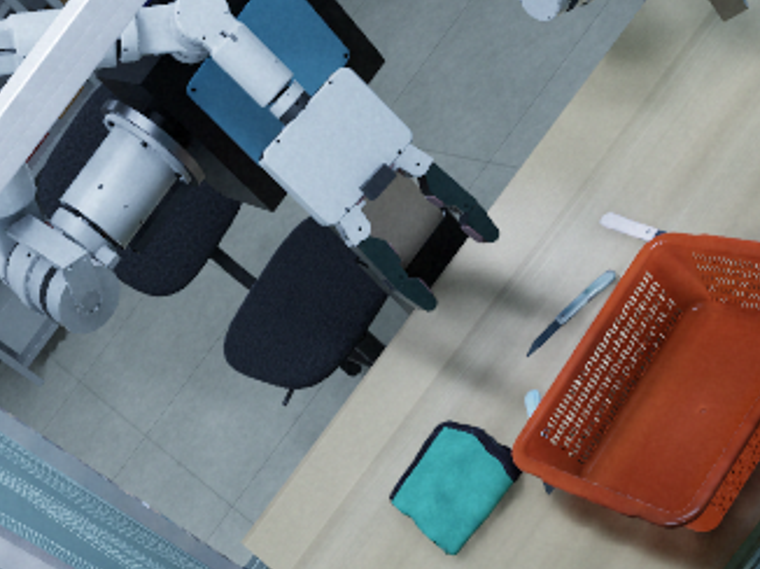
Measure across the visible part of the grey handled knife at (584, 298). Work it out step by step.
Physical size ~ 15.4 cm
Edges: (529, 347), (615, 271)
Size in pixels = sqrt((615 - 529)**2 + (347 - 271)**2) = 115 px
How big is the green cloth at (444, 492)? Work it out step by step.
Physical size ~ 16.0 cm
Edges: (417, 529), (489, 436)
Size in pixels = sqrt((489 - 417)**2 + (529 - 436)**2) = 118 px
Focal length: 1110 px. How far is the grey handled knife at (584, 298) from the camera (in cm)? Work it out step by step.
Distance = focal length * physical size / size in pixels = 1110 * 15.4 / 115 = 148.6 cm
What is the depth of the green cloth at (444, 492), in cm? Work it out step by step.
Distance = focal length * physical size / size in pixels = 1110 * 16.0 / 118 = 150.5 cm
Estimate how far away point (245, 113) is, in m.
1.564
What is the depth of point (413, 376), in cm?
171.1
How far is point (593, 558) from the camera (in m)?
1.330
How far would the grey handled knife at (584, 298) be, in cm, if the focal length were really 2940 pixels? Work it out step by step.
Distance = focal length * physical size / size in pixels = 2940 * 15.4 / 115 = 393.7 cm
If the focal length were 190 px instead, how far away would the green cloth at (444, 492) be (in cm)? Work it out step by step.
Distance = focal length * physical size / size in pixels = 190 * 16.0 / 118 = 25.8 cm
